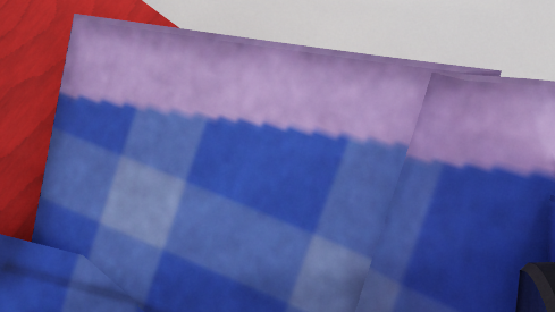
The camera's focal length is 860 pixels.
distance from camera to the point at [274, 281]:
6.3in
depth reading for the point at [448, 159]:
5.5in
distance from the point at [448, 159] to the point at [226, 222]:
1.8in
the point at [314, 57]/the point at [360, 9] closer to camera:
The point at [314, 57]
